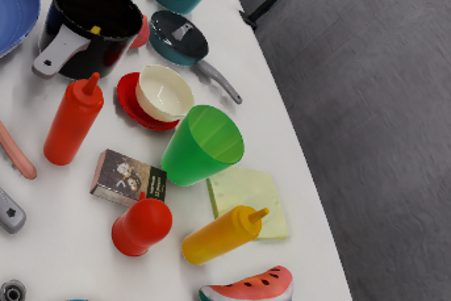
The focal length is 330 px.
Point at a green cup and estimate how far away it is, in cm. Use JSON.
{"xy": [187, 162], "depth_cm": 33.8}
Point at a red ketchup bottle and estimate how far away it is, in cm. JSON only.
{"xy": [74, 118], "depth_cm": 24.2}
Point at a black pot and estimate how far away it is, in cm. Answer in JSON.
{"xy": [104, 8], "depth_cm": 37.6}
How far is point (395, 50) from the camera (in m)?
0.707
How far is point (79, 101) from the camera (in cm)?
23.3
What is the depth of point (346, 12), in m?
0.830
